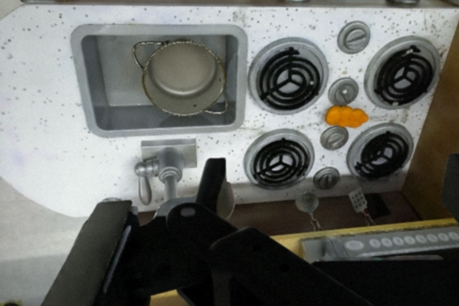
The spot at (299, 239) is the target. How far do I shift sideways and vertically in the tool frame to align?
It's 2.4cm to the right and 24.2cm down in the gripper's frame.
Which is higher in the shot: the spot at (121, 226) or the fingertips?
In the shot, the fingertips appear higher than the spot at (121, 226).
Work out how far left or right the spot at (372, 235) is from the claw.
It's 12.2cm to the right.
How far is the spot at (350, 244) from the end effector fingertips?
My estimate: 38.5cm.
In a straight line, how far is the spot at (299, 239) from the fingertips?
The gap is 37.6cm.
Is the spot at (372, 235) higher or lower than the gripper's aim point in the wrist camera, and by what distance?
That's 24.5cm down, gripper frame.
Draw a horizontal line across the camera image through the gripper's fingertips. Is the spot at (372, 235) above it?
No.
